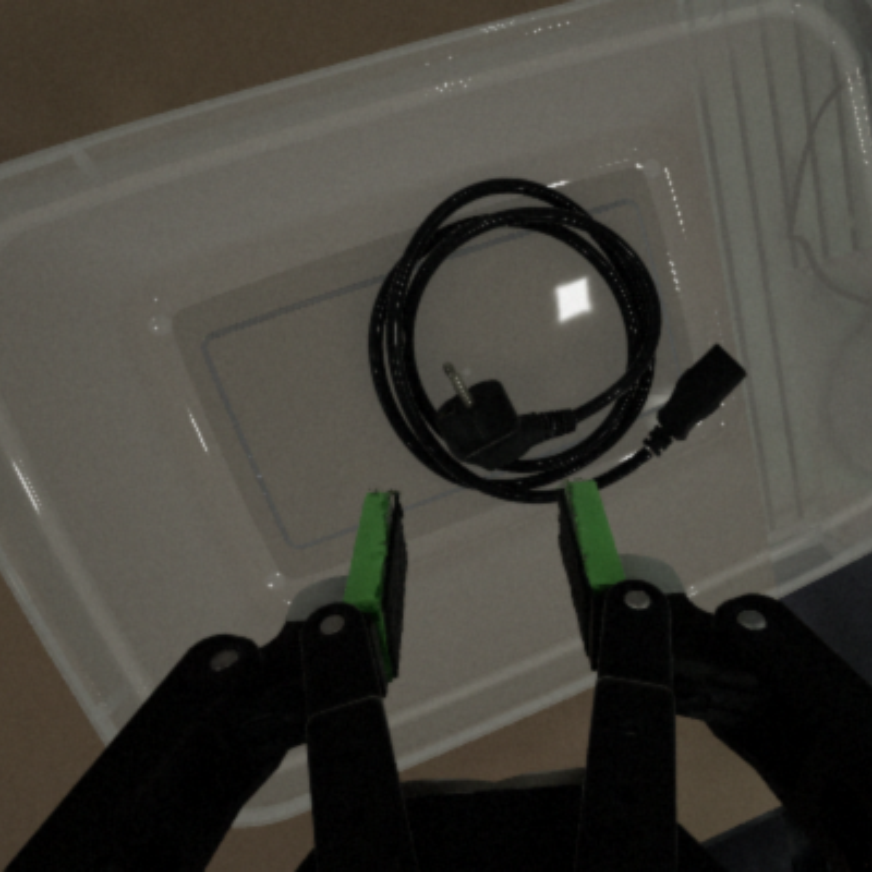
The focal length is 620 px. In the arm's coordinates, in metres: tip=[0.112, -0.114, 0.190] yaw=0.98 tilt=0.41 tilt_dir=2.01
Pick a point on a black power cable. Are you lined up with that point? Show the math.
Black power cable: pixel (482, 439)
Where the gripper would land: (415, 432)
Gap right in the image ≈ 0.029 m
Gap up in the image ≈ -0.004 m
Image right, in the arm's axes = (cos(yaw), sin(yaw)) = (cos(0.98), sin(0.98)) = (0.557, 0.830)
Image up, in the arm's axes = (-sin(yaw), cos(yaw)) = (-0.830, 0.557)
Move = gap right × image right + gap up × image up = 0.029 × (0.557, 0.830) + (-0.004) × (-0.830, 0.557) = (0.019, 0.022) m
New position = tip + move = (0.112, -0.114) + (0.019, 0.022) = (0.131, -0.092) m
Distance to move = √(0.019² + 0.022²) = 0.029 m
Lined up (within 0.02 m)? 0.029 ≥ 0.02, so no
